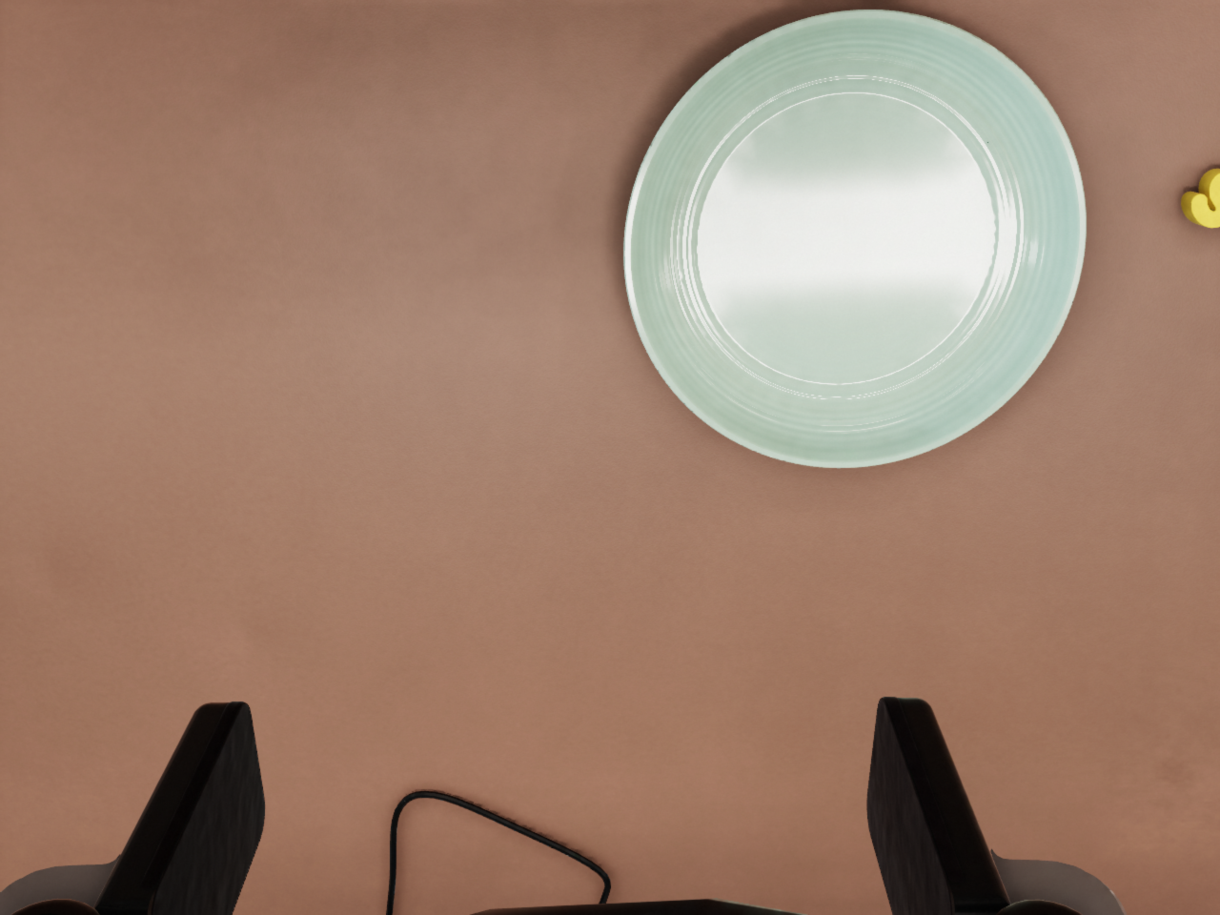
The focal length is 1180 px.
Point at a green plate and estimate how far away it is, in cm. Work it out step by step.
Location: (937, 225)
Opposite edges: (686, 406), (1022, 71)
Apparent size = sqrt((1022 - 686)^2 + (406 - 71)^2) = 474 px
True size: about 20.1 cm
Depth = focal length * true size / apparent size = 1180 * 20.1 / 474 = 50.0 cm
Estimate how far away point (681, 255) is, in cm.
54.0
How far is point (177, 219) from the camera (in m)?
0.55
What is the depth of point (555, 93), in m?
0.52
